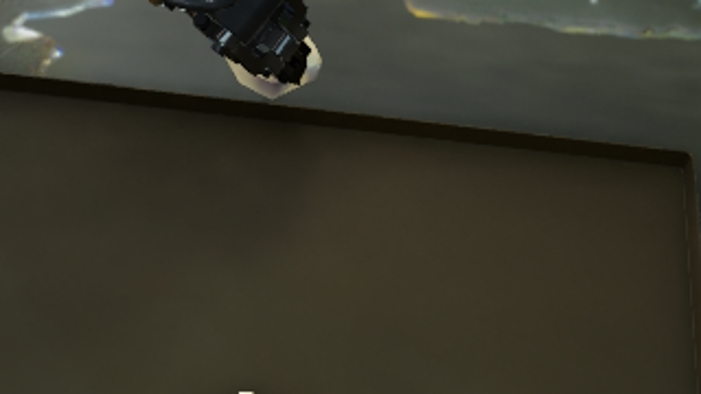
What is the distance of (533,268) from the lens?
2.388ft

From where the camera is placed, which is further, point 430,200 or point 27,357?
point 430,200

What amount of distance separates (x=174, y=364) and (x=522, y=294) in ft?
0.580

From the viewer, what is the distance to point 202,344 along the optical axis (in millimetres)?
688

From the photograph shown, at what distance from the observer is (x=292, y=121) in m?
0.769

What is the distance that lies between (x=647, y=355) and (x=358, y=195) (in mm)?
171

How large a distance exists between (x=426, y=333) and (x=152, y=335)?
132 millimetres

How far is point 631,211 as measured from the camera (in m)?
0.754

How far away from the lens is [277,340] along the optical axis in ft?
2.272

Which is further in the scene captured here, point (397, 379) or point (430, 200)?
point (430, 200)

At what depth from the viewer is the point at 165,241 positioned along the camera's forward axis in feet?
2.364

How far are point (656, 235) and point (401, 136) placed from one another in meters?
0.146

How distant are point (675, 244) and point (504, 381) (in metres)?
0.130

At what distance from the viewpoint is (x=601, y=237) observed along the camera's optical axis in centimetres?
74.2

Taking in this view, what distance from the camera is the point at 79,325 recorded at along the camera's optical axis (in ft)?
2.263

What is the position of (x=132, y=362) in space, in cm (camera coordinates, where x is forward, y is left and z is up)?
(68.0, 10.2, -7.8)

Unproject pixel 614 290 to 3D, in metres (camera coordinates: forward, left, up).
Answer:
(0.724, -0.136, -0.048)

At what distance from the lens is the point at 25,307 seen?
27.28 inches

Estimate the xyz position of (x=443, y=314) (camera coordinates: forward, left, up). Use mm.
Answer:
(708, -46, -59)
